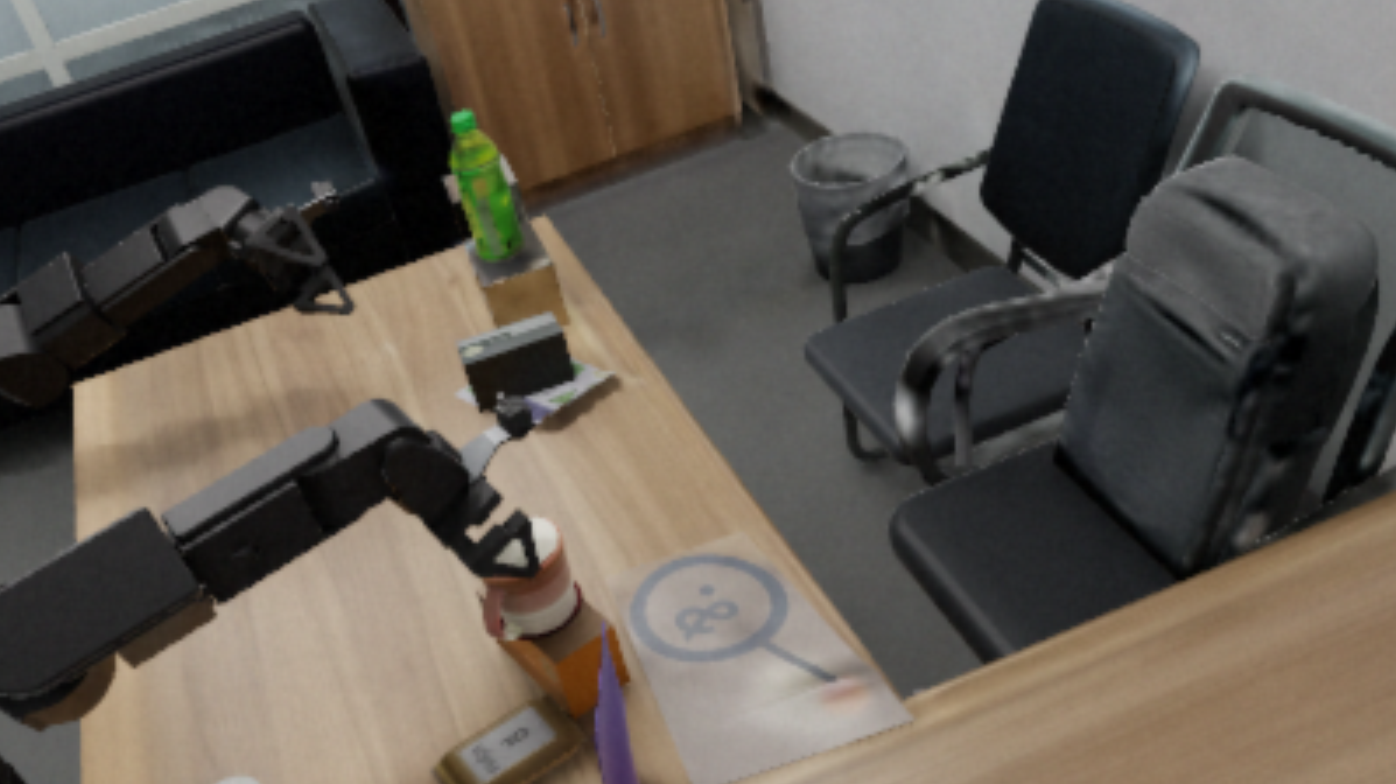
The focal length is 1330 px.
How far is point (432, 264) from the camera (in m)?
2.058
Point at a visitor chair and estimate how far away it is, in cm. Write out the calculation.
Pixel: (1121, 134)
Endpoints: (839, 401), (1174, 24)
Size in the image = sqrt((1174 - 839)^2 + (401 - 24)^2) = 504 px
Actual size: about 76.0 cm
Depth = focal length * actual size / size in the image = 1330 * 76.0 / 504 = 200.6 cm
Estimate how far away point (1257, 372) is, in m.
1.508
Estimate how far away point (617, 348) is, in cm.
176.9
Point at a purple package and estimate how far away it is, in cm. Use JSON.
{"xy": [614, 768], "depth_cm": 108.6}
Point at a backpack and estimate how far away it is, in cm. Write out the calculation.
Pixel: (1268, 316)
Endpoints: (1143, 549), (1290, 182)
Size in the image = sqrt((1290 - 1143)^2 + (549 - 182)^2) = 395 px
Actual size: about 47.6 cm
Depth = focal length * actual size / size in the image = 1330 * 47.6 / 395 = 160.3 cm
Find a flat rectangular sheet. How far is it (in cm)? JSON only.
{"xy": [760, 659], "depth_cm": 129.0}
